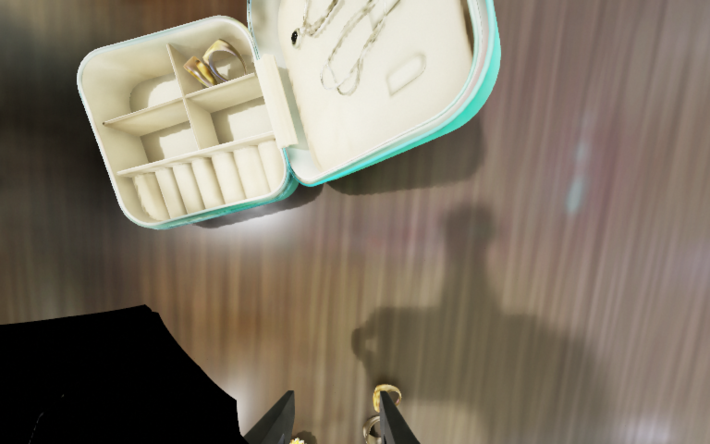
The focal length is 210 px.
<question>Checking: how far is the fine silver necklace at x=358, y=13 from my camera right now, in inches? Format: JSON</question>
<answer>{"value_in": 3.1}</answer>
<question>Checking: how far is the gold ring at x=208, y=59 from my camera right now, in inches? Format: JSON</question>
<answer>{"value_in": 4.6}</answer>
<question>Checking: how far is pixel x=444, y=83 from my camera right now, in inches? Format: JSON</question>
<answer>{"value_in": 2.6}</answer>
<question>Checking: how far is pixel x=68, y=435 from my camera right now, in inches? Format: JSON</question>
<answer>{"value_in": 0.4}</answer>
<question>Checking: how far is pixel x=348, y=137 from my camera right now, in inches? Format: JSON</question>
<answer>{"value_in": 4.0}</answer>
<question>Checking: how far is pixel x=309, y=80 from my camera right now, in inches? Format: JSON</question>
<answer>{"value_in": 4.3}</answer>
